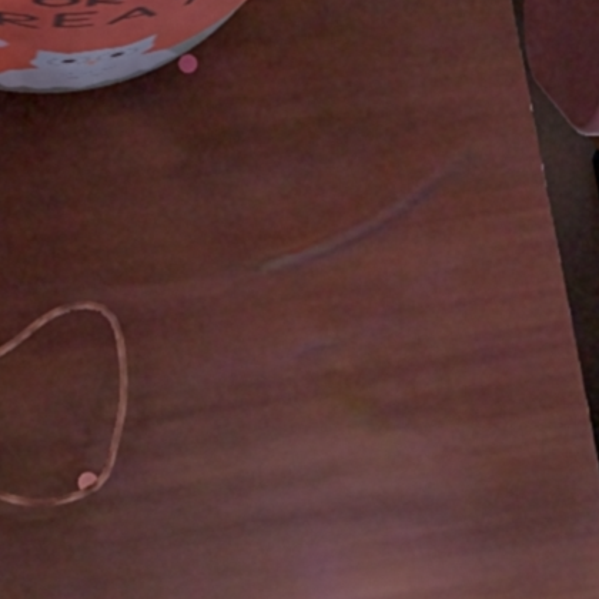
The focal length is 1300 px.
**Question:** Checking: how far is point (230, 352) from my camera right now?
**Answer:** about 306 mm

**Question:** What's the depth of point (17, 265) in this frame?
**Answer:** about 297 mm

**Question:** What's the distance from my viewpoint to point (304, 119)?
**Answer:** about 316 mm

**Question:** Can you tell how far point (451, 502) is from the camera?
**Answer:** about 314 mm

**Question:** Estimate how far from the lens point (110, 214) is.
**Answer:** about 303 mm

**Question:** Quick check: how far is point (17, 265) from point (110, 214)?
**Answer:** about 25 mm

**Question:** Would you say point (27, 489) lies more than 500 mm from where the camera is?
**Answer:** no

